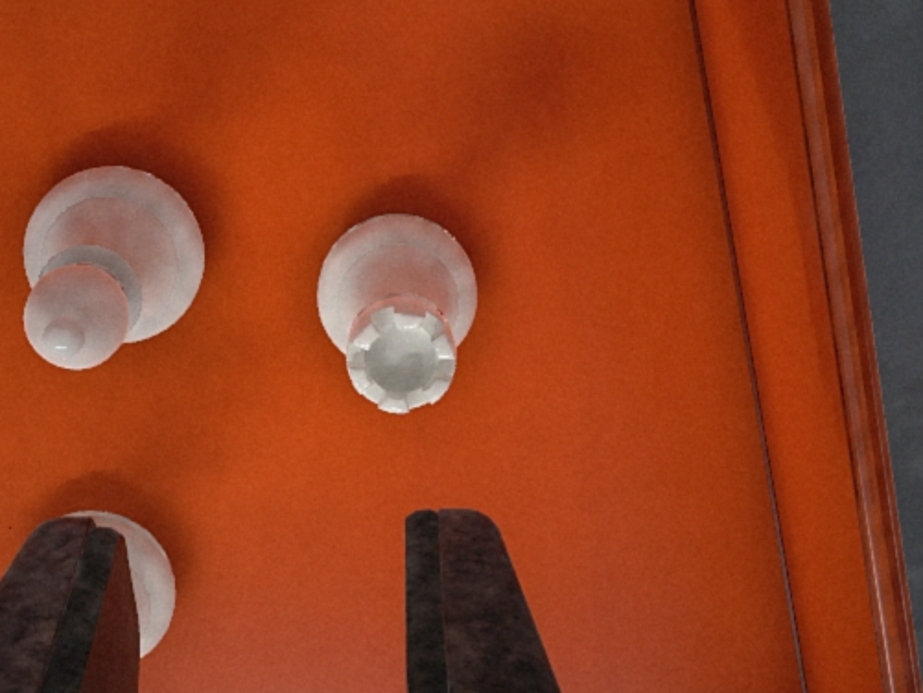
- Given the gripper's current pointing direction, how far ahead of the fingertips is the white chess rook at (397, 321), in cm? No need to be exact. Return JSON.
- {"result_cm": 4}
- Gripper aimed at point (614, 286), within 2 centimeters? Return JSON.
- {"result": false}
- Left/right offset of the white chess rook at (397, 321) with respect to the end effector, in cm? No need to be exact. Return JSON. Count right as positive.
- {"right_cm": 1}
